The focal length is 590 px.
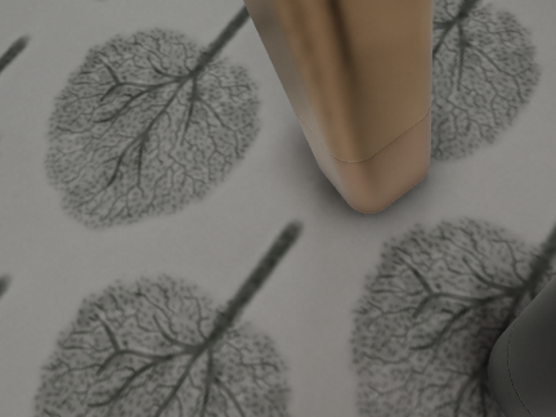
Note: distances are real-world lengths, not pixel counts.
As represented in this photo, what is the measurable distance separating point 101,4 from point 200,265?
7.6 centimetres

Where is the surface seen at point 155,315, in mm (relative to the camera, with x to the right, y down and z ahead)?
(-24, 21, 122)

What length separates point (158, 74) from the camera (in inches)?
5.61

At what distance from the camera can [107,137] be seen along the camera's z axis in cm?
14.0

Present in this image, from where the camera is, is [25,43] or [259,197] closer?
[259,197]

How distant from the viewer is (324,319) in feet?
0.374

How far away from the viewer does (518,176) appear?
0.376ft

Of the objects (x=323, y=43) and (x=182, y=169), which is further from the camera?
(x=182, y=169)

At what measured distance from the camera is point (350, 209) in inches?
4.74

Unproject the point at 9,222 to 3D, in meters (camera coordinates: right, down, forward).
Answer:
(-0.058, 0.003, 0.137)

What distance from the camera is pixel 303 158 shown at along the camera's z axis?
127mm

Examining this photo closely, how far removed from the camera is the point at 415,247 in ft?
0.376

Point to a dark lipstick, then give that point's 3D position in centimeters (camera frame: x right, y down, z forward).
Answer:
(498, 368), at (3.4, 2.4, 8.8)

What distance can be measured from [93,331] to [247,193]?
4.1cm

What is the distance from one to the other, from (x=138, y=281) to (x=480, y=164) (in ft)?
0.244

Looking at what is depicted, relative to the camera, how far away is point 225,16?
14.4 cm

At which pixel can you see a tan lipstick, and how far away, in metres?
(403, 155), 0.099 metres

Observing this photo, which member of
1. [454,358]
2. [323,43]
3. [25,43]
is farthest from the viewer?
[25,43]

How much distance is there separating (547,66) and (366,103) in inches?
2.65
